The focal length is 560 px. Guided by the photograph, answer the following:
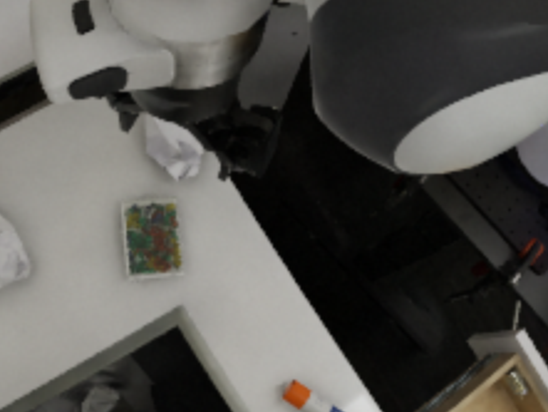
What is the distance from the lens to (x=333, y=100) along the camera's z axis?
19.5cm

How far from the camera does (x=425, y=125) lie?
17.9 cm

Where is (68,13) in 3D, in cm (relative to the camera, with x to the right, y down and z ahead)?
(-10.7, -9.7, 26.5)

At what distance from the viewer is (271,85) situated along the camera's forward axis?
1199mm

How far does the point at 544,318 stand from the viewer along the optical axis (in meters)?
0.804

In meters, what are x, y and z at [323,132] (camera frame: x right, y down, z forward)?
(0.150, -0.222, 1.693)

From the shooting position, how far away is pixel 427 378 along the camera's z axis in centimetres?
154.8

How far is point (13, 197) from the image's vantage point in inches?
25.74

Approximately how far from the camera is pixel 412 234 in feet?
3.706

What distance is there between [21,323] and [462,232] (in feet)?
2.070

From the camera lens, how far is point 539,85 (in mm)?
171

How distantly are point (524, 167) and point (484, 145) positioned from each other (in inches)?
27.59

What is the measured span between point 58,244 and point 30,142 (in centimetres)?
13.8

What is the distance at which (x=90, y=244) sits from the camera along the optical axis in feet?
2.153

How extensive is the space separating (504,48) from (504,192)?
735 mm

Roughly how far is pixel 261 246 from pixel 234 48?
0.438 metres

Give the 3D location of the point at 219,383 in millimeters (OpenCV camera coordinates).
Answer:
(-66, 208, 638)
